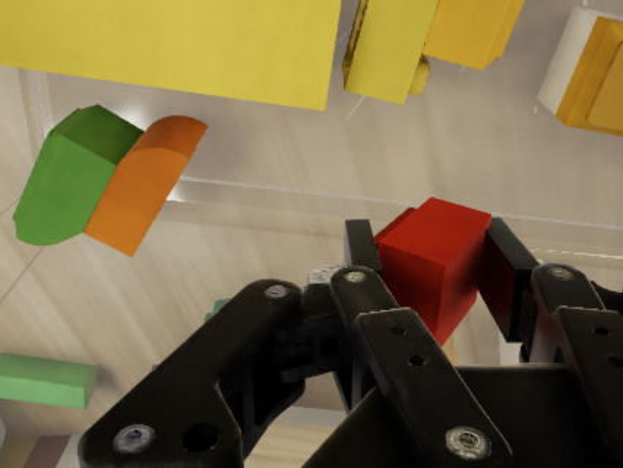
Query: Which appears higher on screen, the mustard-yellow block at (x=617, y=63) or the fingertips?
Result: the mustard-yellow block at (x=617, y=63)
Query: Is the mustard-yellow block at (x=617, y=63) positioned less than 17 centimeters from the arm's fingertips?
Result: yep
